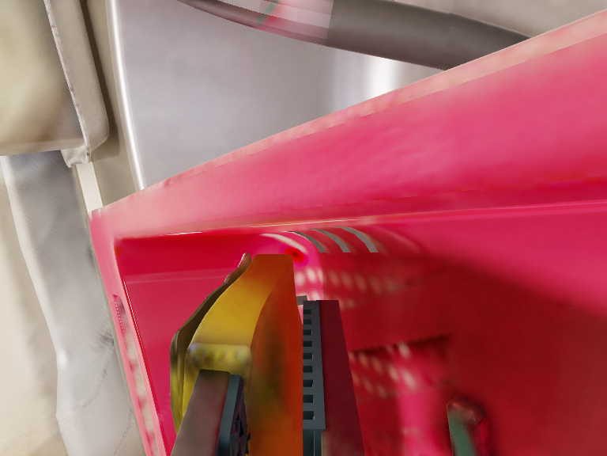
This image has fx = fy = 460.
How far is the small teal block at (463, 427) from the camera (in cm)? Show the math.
True size ≈ 1.3 cm
Edges: (449, 429), (487, 424)
Size in the image = √((487 − 449)² + (429 − 424)²) = 38 px
Distance from the camera = focal length × true size / size in the image = 460 × 1.3 / 38 = 15.7 cm
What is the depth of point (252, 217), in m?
0.08
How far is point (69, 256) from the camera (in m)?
0.32
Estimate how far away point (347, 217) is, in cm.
6.4
